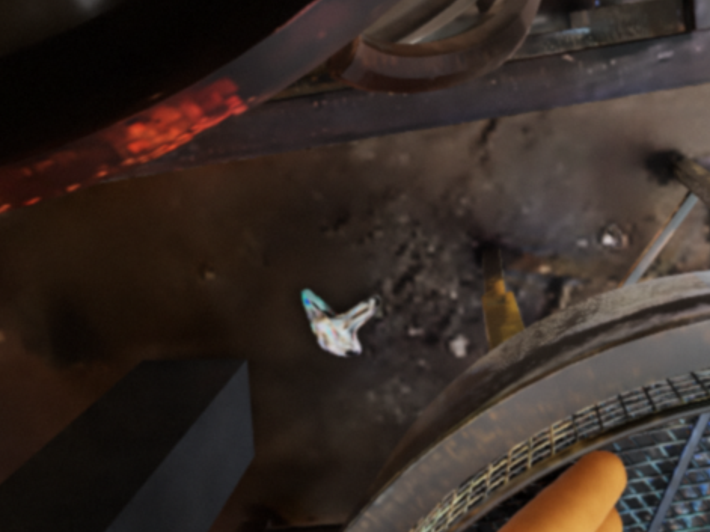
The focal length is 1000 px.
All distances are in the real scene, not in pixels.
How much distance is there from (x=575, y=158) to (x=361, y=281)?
30.3cm

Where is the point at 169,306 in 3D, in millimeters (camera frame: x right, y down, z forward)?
(-226, 52, 1293)

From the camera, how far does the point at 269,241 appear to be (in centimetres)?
125.6

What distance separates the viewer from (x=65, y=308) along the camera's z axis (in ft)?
4.308

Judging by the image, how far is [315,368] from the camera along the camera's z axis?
50.53 inches

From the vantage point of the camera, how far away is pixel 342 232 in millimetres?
1239

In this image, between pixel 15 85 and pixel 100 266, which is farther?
pixel 100 266

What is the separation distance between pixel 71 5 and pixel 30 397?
106.8cm

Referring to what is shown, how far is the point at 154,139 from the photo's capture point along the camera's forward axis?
1.026 ft

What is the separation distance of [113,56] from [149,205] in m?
0.938

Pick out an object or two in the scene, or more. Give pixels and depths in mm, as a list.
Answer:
- crumpled whitish litter [342,335]: 1244 mm
- curved metal strip [505,26]: 494 mm

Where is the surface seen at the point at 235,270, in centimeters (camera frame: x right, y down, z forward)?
(-14.3, 0.7, 127.0)

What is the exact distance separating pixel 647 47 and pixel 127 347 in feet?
2.965

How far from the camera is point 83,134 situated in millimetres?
315

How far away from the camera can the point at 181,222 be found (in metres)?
1.266

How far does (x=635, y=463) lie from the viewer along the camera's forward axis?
0.549 m

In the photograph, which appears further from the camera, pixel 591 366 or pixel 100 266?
pixel 100 266
